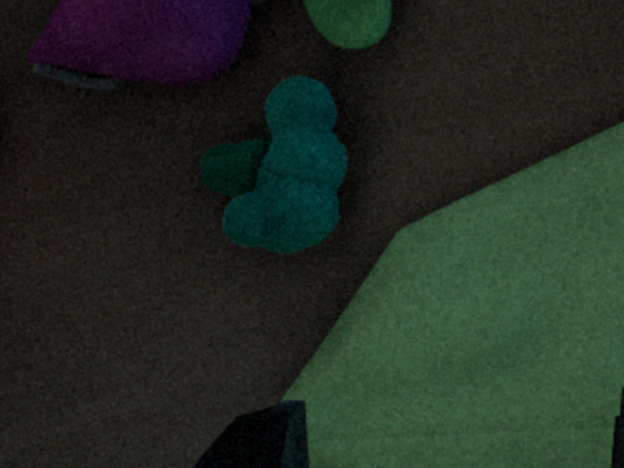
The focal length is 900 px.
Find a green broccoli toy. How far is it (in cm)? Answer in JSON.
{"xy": [299, 213], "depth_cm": 27.8}
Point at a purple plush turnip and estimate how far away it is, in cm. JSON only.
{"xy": [162, 25], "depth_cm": 27.7}
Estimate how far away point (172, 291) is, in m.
0.315
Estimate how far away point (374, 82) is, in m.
0.313
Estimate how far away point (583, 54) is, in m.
0.307
